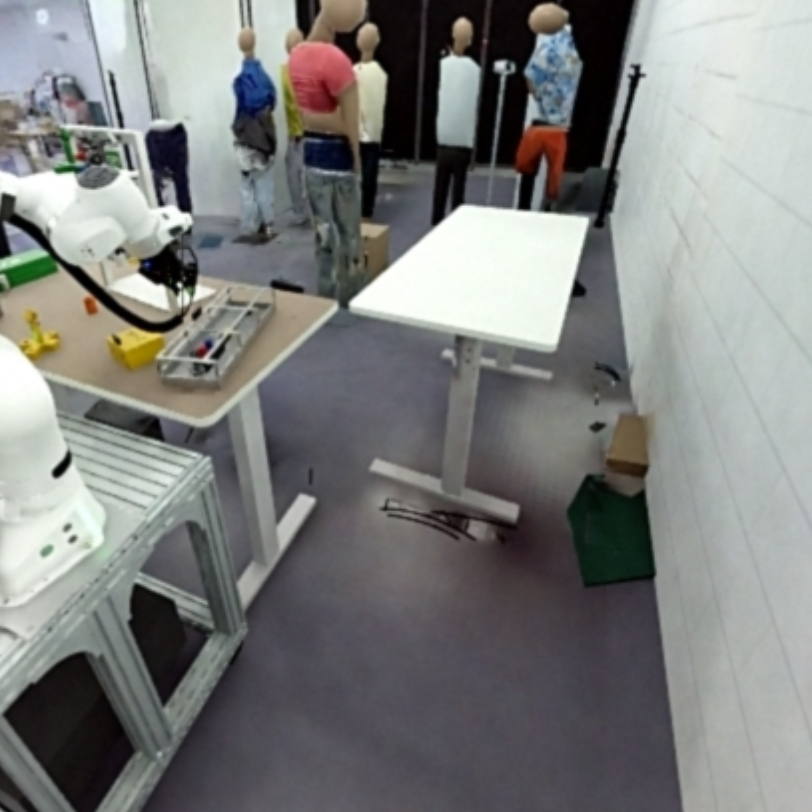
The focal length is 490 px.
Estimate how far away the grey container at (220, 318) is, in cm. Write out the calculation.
Actual size ≈ 16.5 cm
Edge pixels: (191, 318), (245, 356)
Size in pixels = sqrt((245 - 191)^2 + (356 - 318)^2) = 66 px
Distance = focal length * actual size / size in pixels = 490 * 16.5 / 66 = 122.5 cm
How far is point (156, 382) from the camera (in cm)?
108.0
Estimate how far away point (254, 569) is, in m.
1.63
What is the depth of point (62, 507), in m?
0.83
